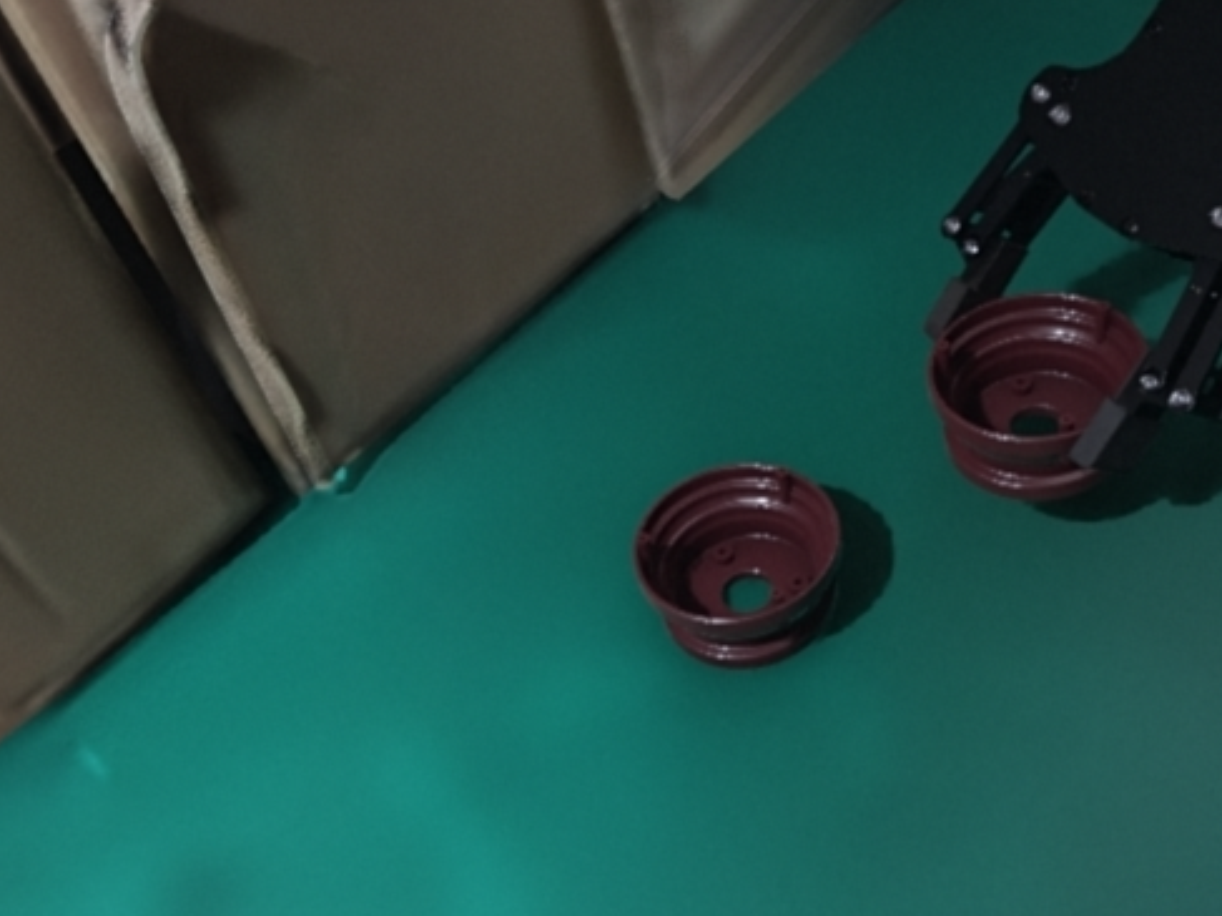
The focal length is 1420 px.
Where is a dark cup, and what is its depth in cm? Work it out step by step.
Pixel: (979, 372)
Edges: (996, 494), (1056, 291)
Size in pixels = √((1056 - 996)² + (494 - 291)²) = 212 px
Actual size ≈ 6.2 cm
Depth = focal length · actual size / size in pixels = 1420 · 6.2 / 212 = 41.5 cm
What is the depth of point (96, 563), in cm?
43.4
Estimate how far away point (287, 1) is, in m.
0.398
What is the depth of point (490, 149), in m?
0.478
